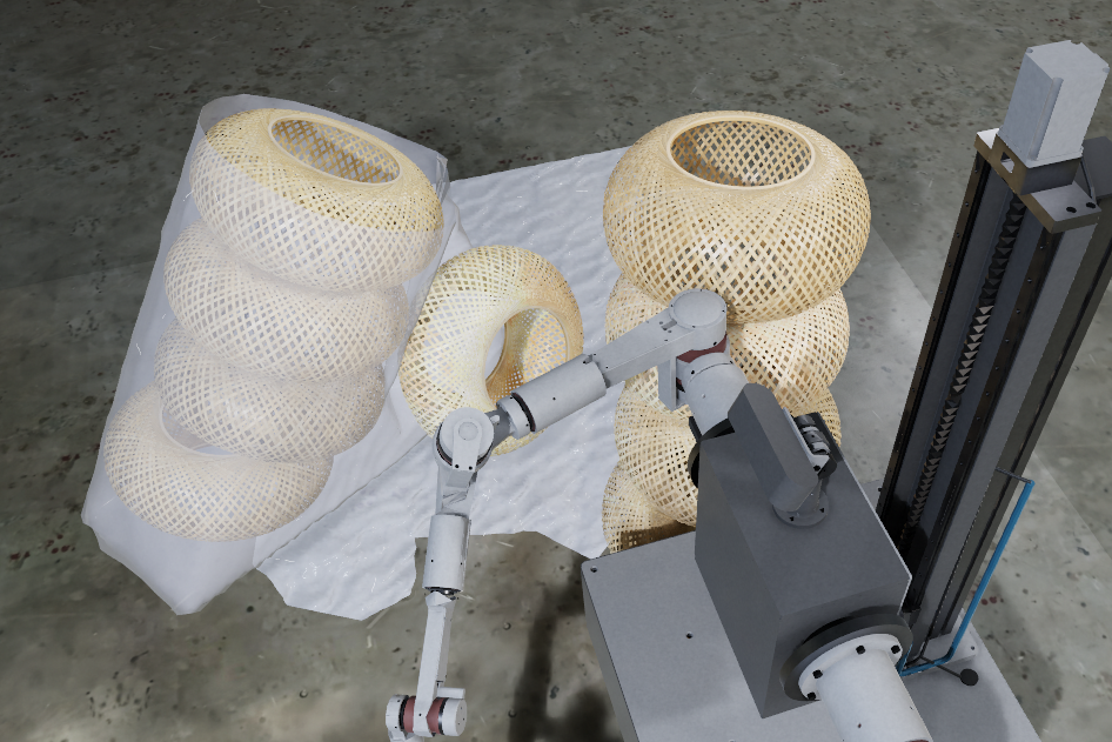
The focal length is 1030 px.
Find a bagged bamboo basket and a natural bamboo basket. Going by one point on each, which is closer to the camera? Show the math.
Bagged bamboo basket: pixel (377, 198), depth ≈ 175.8 cm
Natural bamboo basket: pixel (475, 385), depth ≈ 208.4 cm
Depths: 175.8 < 208.4
Closer to the camera: bagged bamboo basket
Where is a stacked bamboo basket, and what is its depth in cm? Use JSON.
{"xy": [727, 208], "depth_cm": 150.0}
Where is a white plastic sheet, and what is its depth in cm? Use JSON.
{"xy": [349, 553], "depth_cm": 214.2}
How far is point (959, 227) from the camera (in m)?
1.07
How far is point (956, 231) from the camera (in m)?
1.07
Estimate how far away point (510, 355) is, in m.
2.41
